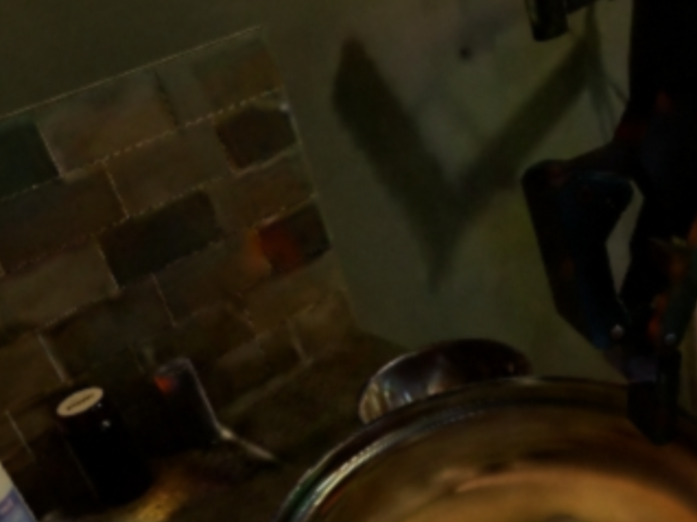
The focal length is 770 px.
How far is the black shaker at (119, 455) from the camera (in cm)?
56.5
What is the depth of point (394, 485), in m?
0.360
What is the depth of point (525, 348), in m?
0.949
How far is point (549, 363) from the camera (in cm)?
98.2
